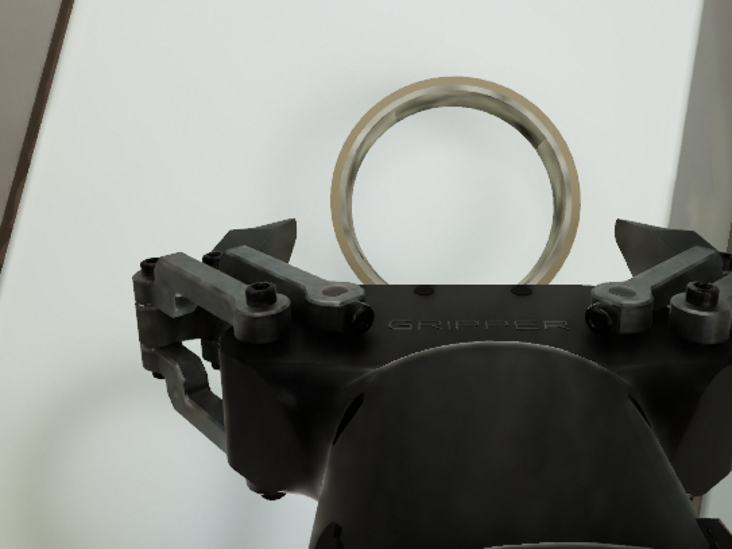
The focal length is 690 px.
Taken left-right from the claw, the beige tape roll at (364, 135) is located 0.03 m left.
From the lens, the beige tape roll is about 0.24 m away.
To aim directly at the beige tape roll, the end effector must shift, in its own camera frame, up.
